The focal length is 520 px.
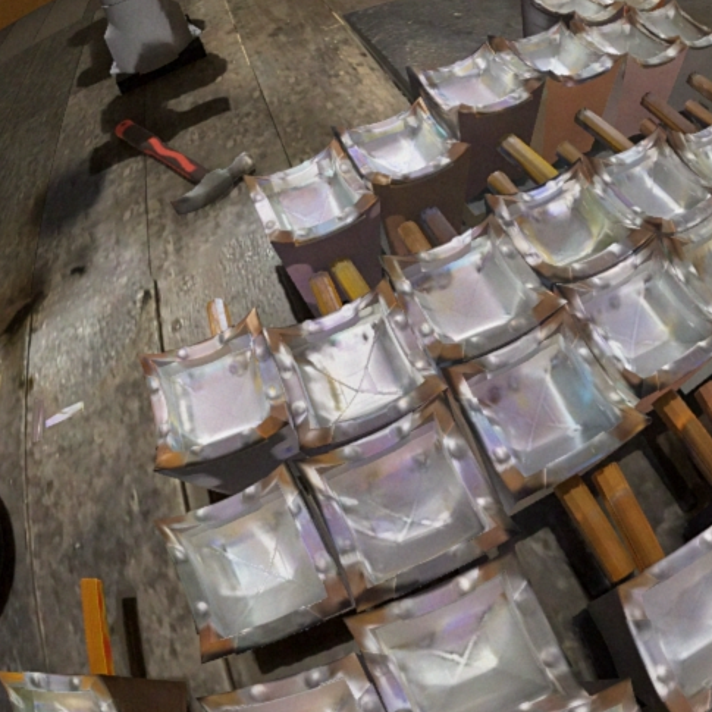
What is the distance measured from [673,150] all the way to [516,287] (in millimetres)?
211

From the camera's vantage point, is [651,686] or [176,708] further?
[176,708]

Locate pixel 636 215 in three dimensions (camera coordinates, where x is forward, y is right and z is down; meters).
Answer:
(0.336, 0.207, -0.100)

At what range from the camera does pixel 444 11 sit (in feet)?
2.293

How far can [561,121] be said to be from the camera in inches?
17.03

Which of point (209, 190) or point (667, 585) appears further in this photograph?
point (209, 190)

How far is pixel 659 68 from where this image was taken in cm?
40.0

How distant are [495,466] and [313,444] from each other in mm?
102

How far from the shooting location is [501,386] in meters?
0.315

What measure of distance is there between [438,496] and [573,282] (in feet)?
0.541

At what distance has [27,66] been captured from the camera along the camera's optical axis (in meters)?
1.028

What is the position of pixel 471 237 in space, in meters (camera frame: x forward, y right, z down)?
(0.351, 0.081, -0.082)

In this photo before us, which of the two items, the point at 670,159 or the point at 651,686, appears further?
the point at 670,159

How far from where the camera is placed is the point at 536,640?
0.743ft

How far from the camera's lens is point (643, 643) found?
212 millimetres

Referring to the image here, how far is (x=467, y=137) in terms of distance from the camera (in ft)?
1.341

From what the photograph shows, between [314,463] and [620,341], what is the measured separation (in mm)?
216
